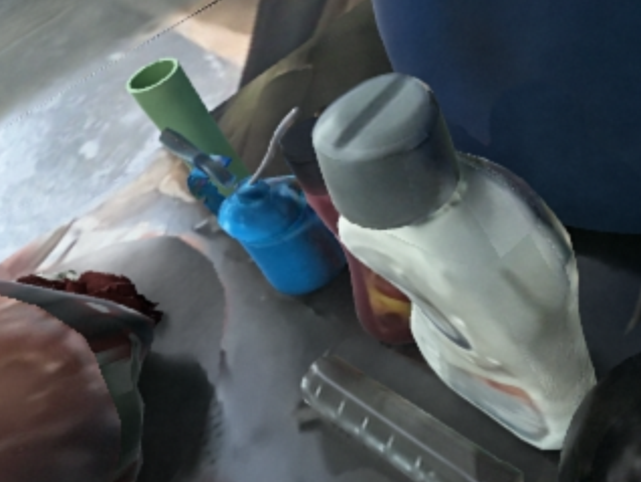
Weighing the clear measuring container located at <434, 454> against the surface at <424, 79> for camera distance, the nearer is the clear measuring container located at <434, 454>.
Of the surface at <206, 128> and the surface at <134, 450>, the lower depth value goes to the surface at <134, 450>.
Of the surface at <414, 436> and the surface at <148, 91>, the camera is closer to the surface at <414, 436>.
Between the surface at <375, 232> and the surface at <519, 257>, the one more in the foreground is the surface at <519, 257>.
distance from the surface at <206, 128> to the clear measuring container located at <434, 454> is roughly 0.341 m
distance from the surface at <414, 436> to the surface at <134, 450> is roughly 0.194 m
